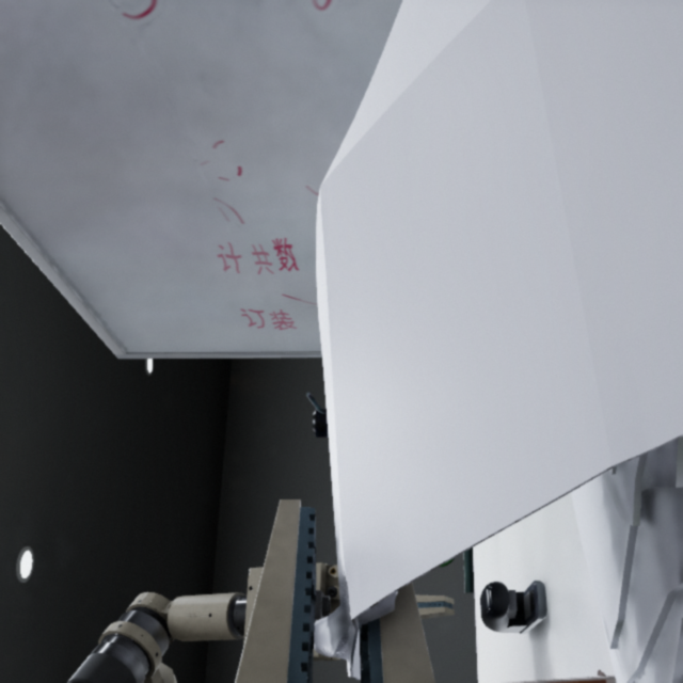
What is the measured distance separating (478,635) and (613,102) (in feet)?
4.081

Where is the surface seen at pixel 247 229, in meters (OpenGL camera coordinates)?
(-0.093, 0.110, -0.787)

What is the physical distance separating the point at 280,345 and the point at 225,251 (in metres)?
0.251

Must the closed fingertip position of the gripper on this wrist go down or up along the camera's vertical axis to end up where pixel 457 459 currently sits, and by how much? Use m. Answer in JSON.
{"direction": "up", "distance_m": 0.027}

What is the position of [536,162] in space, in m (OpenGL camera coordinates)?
(0.026, 0.024, -0.108)

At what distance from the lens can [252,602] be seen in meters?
0.751

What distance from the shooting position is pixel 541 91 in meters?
0.109

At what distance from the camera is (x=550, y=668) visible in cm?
63.4

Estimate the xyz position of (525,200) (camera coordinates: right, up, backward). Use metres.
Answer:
(0.025, 0.019, -0.108)

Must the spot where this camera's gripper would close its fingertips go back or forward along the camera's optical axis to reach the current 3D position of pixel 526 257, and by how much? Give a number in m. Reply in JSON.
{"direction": "back", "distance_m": 0.060}

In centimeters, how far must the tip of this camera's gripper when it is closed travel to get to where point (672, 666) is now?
7.9

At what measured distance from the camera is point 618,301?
9.2 centimetres

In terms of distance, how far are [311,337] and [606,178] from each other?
0.936 metres

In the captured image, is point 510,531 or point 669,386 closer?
point 669,386

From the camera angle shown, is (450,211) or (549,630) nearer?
(450,211)

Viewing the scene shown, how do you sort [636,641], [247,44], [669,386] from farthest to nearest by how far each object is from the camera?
[247,44] > [636,641] > [669,386]

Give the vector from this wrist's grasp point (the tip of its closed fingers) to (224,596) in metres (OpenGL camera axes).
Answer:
(-0.112, -0.204, -0.612)

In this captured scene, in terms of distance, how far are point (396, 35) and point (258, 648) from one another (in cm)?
13.5

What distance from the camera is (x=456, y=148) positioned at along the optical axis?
124mm

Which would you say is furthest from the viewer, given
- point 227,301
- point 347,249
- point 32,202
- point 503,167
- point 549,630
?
point 227,301

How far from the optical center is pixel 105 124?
0.642 m

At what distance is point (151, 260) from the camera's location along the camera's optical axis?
0.850 meters

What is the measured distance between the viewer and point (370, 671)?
124 mm

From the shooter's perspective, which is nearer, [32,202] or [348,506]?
[348,506]

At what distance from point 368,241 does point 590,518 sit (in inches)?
5.45

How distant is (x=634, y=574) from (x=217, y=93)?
1.654 feet

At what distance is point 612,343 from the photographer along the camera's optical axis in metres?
0.091
